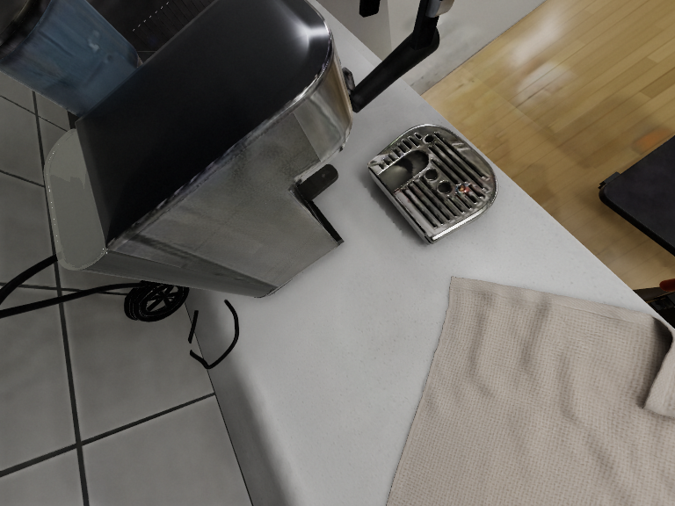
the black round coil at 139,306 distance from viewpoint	0.38 metres
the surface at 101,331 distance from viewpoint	0.36 metres
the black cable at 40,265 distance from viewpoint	0.26 metres
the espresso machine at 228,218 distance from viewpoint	0.24 metres
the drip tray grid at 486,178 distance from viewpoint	0.37 metres
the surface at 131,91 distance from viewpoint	0.23 metres
